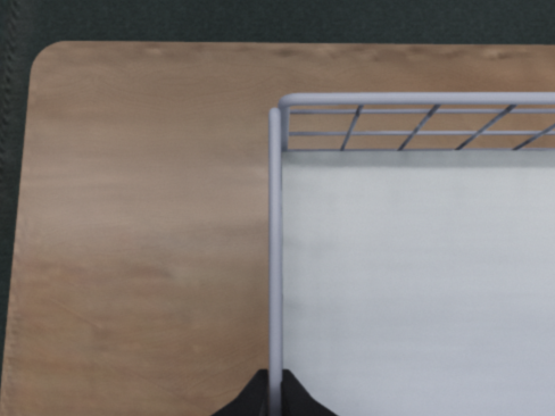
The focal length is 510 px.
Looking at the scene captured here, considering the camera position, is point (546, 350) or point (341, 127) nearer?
point (546, 350)

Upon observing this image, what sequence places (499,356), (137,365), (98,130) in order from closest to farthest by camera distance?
1. (499,356)
2. (137,365)
3. (98,130)

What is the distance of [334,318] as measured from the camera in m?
0.20

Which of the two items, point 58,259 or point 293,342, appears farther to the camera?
point 58,259

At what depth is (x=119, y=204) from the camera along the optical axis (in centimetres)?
41.7

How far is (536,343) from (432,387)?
44mm

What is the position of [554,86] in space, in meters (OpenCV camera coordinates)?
(0.236, -0.103, 0.435)

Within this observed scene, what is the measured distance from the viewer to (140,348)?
399mm

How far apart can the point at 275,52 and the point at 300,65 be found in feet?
0.08

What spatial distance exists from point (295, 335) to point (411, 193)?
2.93 inches

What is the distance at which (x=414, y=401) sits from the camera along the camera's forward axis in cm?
19.6

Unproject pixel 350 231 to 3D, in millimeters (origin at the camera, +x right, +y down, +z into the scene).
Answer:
(30, 9, 206)

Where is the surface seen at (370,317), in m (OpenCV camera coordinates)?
(0.037, 0.043, 0.201)

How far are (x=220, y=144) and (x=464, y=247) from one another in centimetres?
26.2

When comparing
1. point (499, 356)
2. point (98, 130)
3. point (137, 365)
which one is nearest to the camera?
point (499, 356)

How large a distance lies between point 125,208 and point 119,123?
0.241 feet

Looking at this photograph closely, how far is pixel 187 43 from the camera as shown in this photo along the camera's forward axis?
0.44 metres

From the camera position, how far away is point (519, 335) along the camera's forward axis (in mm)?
200

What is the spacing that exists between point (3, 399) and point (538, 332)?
15.08 inches

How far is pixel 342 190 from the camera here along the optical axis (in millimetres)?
209

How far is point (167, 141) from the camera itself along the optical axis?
42.6cm

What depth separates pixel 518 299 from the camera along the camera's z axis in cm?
20.2
